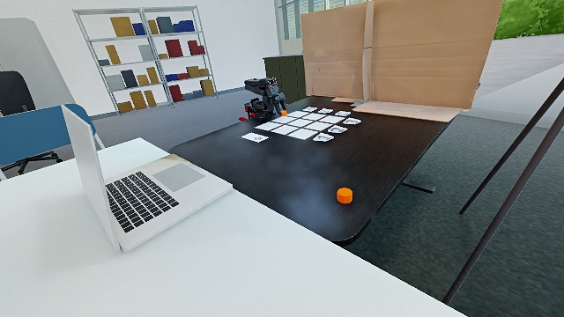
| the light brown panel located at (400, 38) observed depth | 99.0 centimetres |
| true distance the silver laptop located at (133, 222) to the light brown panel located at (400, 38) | 117.3 centimetres |
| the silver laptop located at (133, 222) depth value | 47.2 centimetres |
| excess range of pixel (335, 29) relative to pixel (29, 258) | 73.4 centimetres |
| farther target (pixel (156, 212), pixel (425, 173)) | pixel (425, 173) |
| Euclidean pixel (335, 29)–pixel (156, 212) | 116.2 centimetres |
